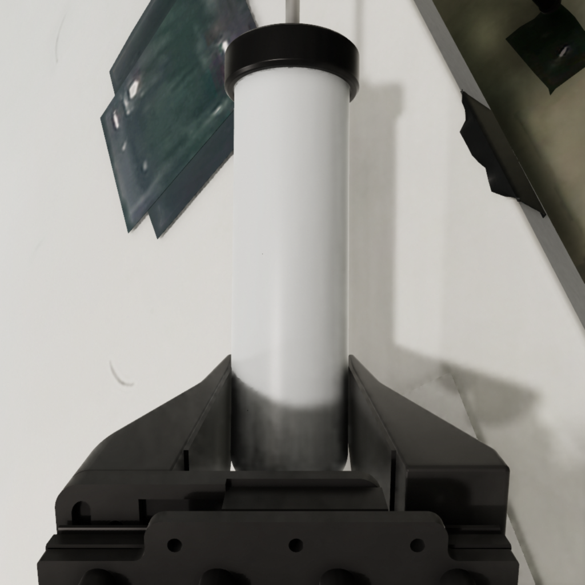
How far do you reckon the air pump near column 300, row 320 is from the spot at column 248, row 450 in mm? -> About 40 millimetres, straight-line.
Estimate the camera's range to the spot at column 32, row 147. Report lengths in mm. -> 512 millimetres, roughly.
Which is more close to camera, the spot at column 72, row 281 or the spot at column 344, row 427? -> That would be the spot at column 344, row 427.
